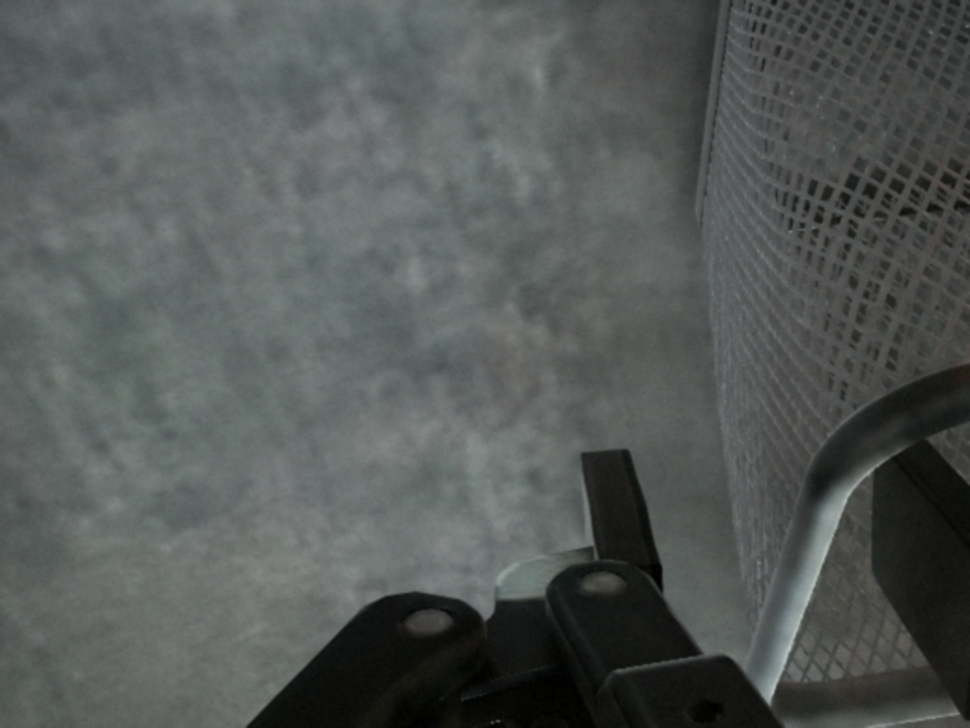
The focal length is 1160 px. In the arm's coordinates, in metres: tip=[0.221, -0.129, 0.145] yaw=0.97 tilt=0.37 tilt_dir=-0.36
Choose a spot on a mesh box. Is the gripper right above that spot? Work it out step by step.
Mesh box: pixel (837, 75)
Going straight down, the gripper lands at: (626, 189)
Error right in the picture ≈ 0.019 m
Error up in the picture ≈ 0.048 m
Picture right, in the arm's axes = (cos(yaw), sin(yaw)) = (cos(0.97), sin(0.97)) = (0.565, 0.825)
Picture up, in the arm's axes = (-sin(yaw), cos(yaw)) = (-0.825, 0.565)
Move = error right × picture right + error up × picture up = 0.019 × (0.565, 0.825) + 0.048 × (-0.825, 0.565) = (-0.029, 0.043) m
New position = tip + move = (0.221, -0.129) + (-0.029, 0.043) = (0.192, -0.086) m
Length of the move = √((-0.029)² + 0.043²) = 0.052 m
Lined up (within 0.02 m)? 0.052 ≥ 0.02, so no
